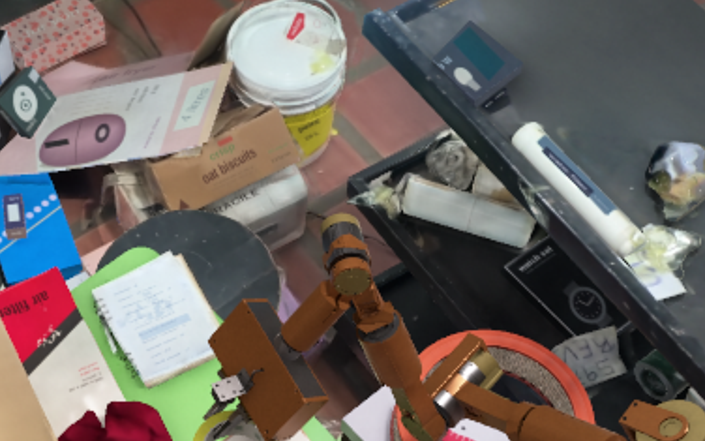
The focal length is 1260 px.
Can you tell how far the small dark green box seen at (x=15, y=102) is from the camera in m?
2.96
How far is the spiral notebook seen at (x=139, y=312) from me, looking through this camera in m?
2.06
How far away from the viewer does the flowered box seen at (x=53, y=27) sit in m?
3.25
Compute the depth of the spot at (x=218, y=430) in camera coordinates. Use m.
1.57
The spot at (x=38, y=316) is how far from the camera in m?
2.01
